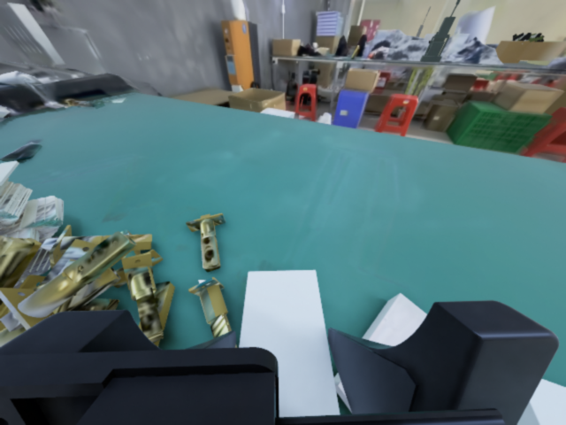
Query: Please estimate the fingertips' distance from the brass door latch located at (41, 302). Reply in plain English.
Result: Estimated at 0.206 metres.
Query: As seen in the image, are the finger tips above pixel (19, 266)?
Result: Nope.
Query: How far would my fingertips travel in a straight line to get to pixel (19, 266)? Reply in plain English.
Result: About 0.282 metres from pixel (19, 266).
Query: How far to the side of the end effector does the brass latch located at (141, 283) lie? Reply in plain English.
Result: 0.154 metres to the left.
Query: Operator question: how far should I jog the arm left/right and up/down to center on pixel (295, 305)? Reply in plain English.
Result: 0.013 metres to the right and 0.010 metres up in the end effector's frame.
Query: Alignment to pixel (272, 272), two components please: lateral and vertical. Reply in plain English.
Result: Jog 0.009 metres to the left and 0.027 metres up.
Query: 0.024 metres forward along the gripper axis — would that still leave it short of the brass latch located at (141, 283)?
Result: Yep
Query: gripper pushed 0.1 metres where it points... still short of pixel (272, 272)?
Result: Nope
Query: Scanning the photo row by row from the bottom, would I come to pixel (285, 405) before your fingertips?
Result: Yep.
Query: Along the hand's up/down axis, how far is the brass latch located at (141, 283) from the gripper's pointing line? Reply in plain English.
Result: A correction of 0.008 metres up.
